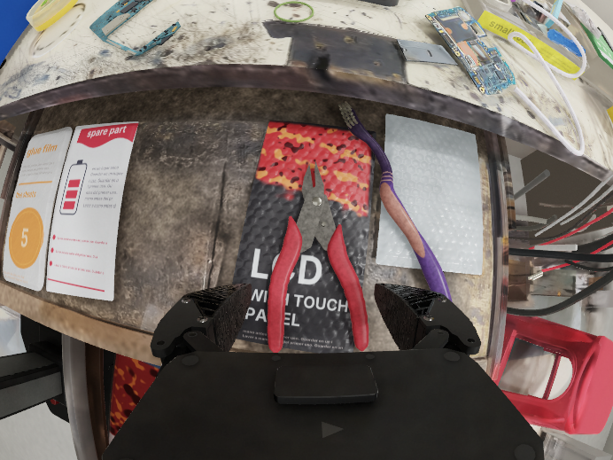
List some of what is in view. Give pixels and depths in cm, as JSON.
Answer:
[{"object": "white red packet", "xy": [73, 222], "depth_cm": 19.1}, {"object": "red plastic stool", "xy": [592, 361], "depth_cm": 43.6}, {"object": "red handled flush cutters", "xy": [306, 230], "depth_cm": 19.9}, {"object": "blue phone mainboard", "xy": [484, 77], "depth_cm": 14.4}, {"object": "white orange packet", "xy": [27, 212], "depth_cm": 18.9}]

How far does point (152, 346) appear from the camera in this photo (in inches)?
3.40

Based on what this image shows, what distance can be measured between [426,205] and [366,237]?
5.9cm

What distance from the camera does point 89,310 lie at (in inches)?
7.36

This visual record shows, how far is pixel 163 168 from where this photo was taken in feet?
0.704

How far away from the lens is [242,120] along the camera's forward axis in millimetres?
227

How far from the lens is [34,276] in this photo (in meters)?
0.178

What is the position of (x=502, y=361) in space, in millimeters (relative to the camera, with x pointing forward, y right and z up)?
(788, 741, -487)

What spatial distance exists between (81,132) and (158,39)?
5.92 inches

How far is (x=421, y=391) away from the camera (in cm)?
4.9

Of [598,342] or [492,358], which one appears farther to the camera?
[598,342]

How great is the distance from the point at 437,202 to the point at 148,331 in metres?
0.257

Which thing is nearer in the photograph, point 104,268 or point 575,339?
point 104,268

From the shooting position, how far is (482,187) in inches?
8.93

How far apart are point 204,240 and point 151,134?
0.387 ft

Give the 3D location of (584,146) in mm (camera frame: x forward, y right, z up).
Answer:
(143, 230, 72)

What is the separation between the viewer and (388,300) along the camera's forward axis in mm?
152

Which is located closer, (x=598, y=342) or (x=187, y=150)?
(x=187, y=150)
